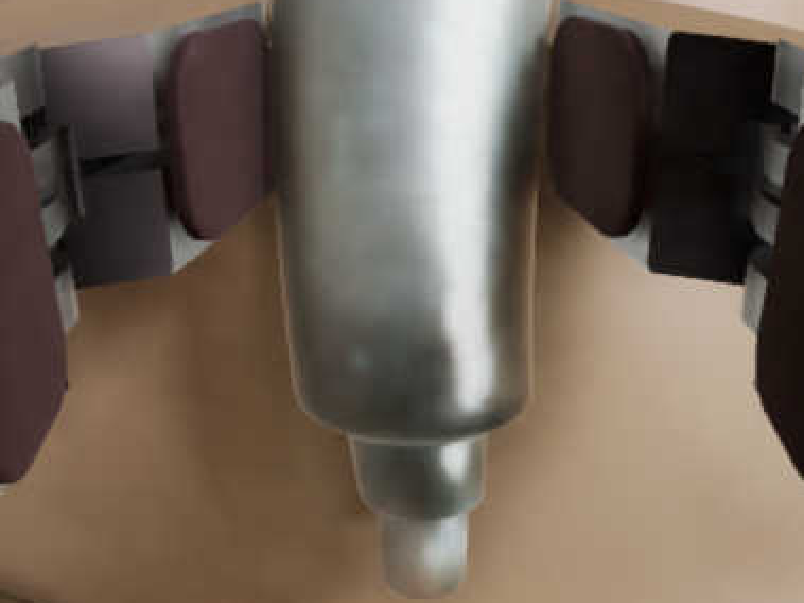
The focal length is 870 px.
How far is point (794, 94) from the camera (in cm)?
8.6
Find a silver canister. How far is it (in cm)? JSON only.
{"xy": [368, 122], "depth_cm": 12.1}
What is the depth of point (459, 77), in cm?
12.1
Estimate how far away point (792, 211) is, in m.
0.072
